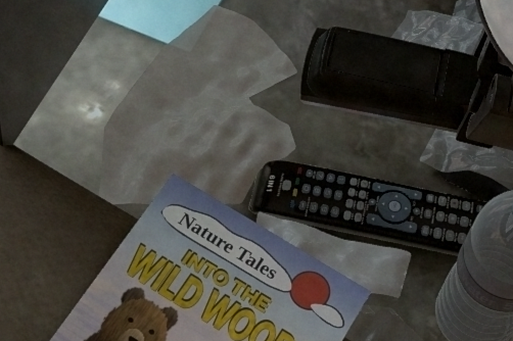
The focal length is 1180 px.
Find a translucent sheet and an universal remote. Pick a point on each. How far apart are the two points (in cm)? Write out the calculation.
Translucent sheet: at (185, 87), depth: about 97.5 cm
Universal remote: at (334, 191), depth: about 91.7 cm
Difference across the image: about 14.7 cm
Depth difference = 97.5 - 91.7 = 5.8 cm
Total distance = sqrt(difference across the image^2 + depth difference^2) = sqrt(14.7^2 + 5.8^2) = 15.8 cm
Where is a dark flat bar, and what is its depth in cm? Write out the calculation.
Position in the image: (389, 103)
Edges: (382, 118), (397, 38)
Size in the image = sqrt((397 - 382)^2 + (118 - 38)^2) = 81 px
Real size: about 4.7 cm
Distance = focal length * real size / size in the image = 1180 * 4.7 / 81 = 68.5 cm
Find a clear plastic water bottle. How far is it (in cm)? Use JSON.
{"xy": [510, 272], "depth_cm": 75.6}
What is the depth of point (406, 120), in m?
0.688
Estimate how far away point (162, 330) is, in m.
0.719
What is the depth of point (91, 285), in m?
0.727
